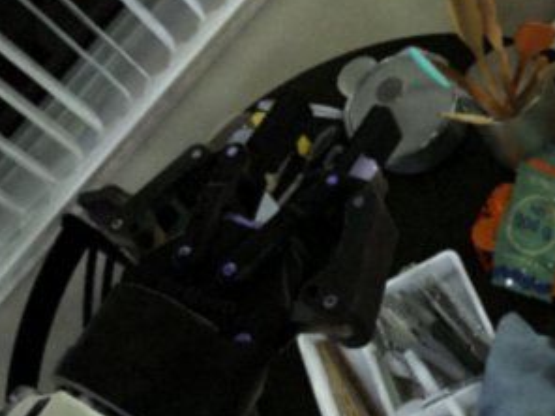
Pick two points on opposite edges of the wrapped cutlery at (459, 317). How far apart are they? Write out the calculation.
Real size: about 18.4 cm
Endpoints: (408, 264), (490, 348)
Size in the image = sqrt((490 - 408)^2 + (348 - 264)^2) = 117 px
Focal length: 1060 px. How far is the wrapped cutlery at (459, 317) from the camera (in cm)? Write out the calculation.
Depth = focal length * real size / size in the image = 1060 * 18.4 / 117 = 166.7 cm
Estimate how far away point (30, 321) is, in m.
1.90
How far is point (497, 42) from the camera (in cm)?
156.4
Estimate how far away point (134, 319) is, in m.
0.40
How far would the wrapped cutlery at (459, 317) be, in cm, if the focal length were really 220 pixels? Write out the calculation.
Depth = focal length * real size / size in the image = 220 * 18.4 / 117 = 34.6 cm
